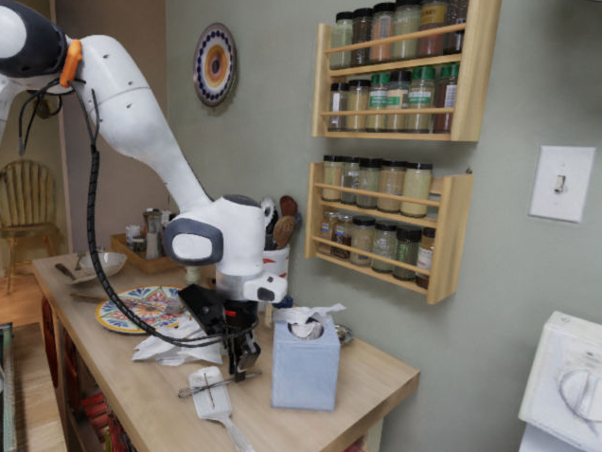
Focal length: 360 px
(1) How far away does the spot at pixel (135, 327) sit from the point where this was shot?
Solution: Approximately 0.840 m.
(2) Depth to the wall spice rack at (477, 78), please.
Solution: Approximately 0.620 m.
(3) Depth reading at the blue grey tissue box at (306, 371)?
Solution: Approximately 0.647 m.
(4) What's the depth to the spot at pixel (435, 389)?
Solution: Approximately 0.811 m.
(5) Say which is more distant from the camera: the spot at pixel (76, 323) or the spot at pixel (482, 41).
Solution: The spot at pixel (76, 323).
(6) Need depth of the spot at pixel (549, 230) from the camera.
Solution: Approximately 0.631 m.
(7) Is the gap between the camera and the spot at pixel (551, 337) smaller than 1.2 m?
Solution: Yes.
(8) What distance separates the spot at pixel (79, 79) from the camera?
Solution: Approximately 0.523 m.
